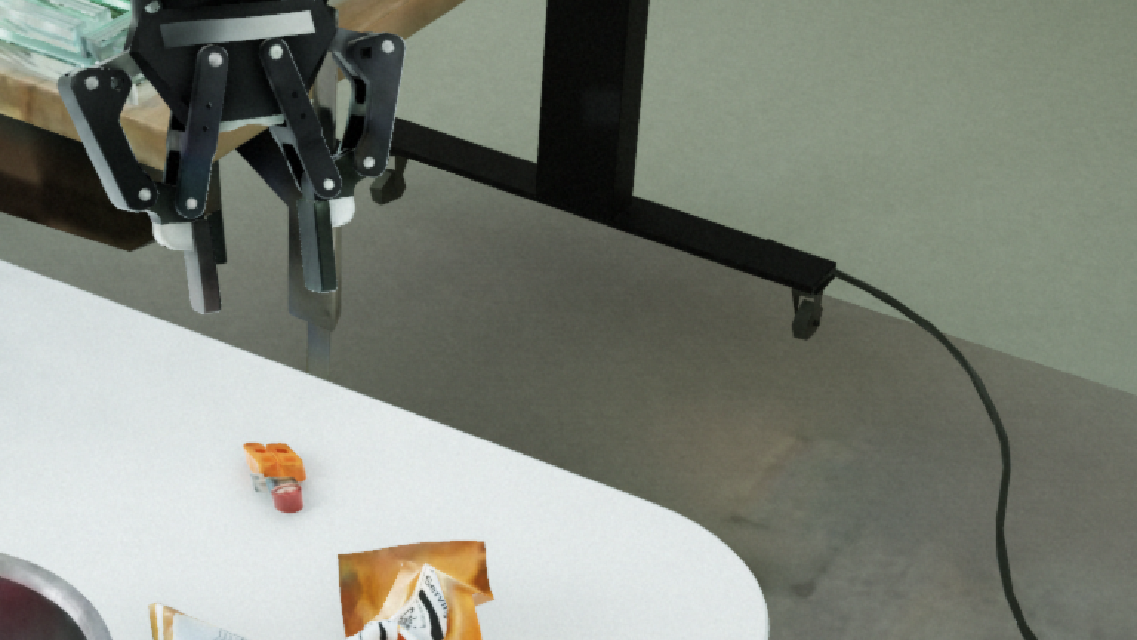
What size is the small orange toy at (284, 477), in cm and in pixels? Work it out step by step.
Physical size: about 2.4 cm
Edges: (250, 477), (306, 477)
Apparent size = 306 - 250 = 56 px
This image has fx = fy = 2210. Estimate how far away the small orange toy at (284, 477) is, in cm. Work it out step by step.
Depth = focal length * physical size / apparent size = 2210 * 2.4 / 56 = 94.7 cm
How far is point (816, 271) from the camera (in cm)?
245.4
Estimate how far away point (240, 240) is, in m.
2.59
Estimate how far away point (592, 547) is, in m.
0.90
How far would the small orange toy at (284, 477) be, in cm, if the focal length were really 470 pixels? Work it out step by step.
Depth = focal length * physical size / apparent size = 470 * 2.4 / 56 = 20.1 cm
